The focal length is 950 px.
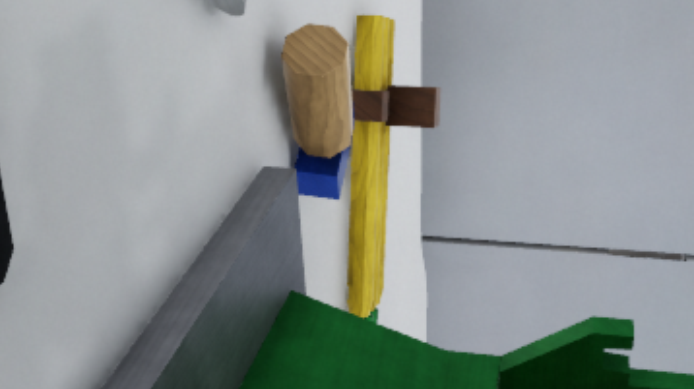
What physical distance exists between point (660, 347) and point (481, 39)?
9.10 inches

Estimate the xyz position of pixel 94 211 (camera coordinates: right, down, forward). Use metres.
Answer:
(-0.048, 0.003, 0.182)

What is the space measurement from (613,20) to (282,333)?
0.35 metres

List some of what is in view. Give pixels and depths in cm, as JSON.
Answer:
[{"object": "sheaf", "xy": [375, 97], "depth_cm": 37.3}, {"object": "handle", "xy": [320, 173], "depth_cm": 30.0}]

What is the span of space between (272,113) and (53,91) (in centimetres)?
12.2

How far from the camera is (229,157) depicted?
251mm

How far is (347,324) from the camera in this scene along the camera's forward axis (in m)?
0.27

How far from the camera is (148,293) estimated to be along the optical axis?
20.7cm

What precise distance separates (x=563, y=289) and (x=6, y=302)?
493mm

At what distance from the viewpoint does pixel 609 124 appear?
0.56 metres

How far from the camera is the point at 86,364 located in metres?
0.18

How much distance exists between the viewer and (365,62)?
1.233 ft

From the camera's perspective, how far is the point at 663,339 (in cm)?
60.4

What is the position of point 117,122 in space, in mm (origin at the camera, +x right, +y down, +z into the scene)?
(-45, -14, 189)

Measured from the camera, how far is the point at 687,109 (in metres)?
0.55
